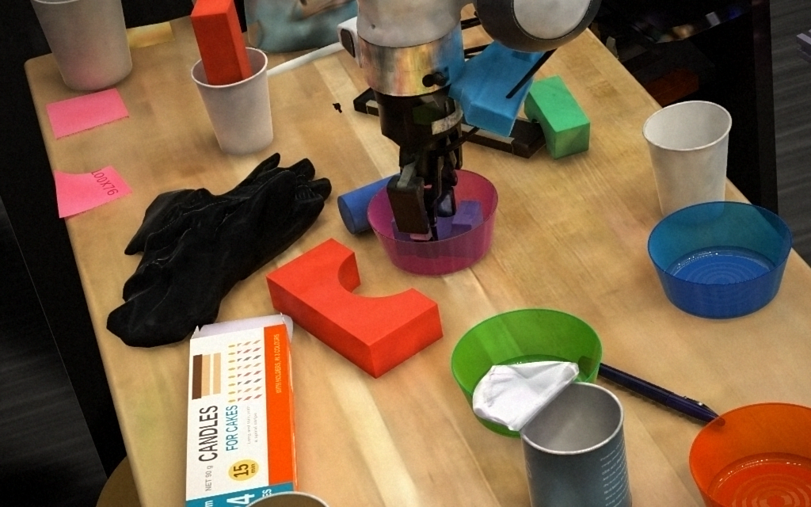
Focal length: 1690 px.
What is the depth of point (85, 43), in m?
1.85
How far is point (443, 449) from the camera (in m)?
1.33
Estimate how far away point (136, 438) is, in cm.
139.5
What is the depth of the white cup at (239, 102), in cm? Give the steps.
Actual size ≈ 6.5 cm
Edge pixels: (206, 111), (269, 95)
Size in pixels = √((269 - 206)² + (111 - 95)²) = 65 px
Depth = focal length × actual size / size in pixels = 1690 × 6.5 / 65 = 169.0 cm
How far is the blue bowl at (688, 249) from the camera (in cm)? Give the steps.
Actual size ≈ 11.9 cm
Edge pixels: (652, 260), (787, 260)
Size in pixels = 787 - 652 = 135 px
Depth = focal length × actual size / size in pixels = 1690 × 11.9 / 135 = 149.0 cm
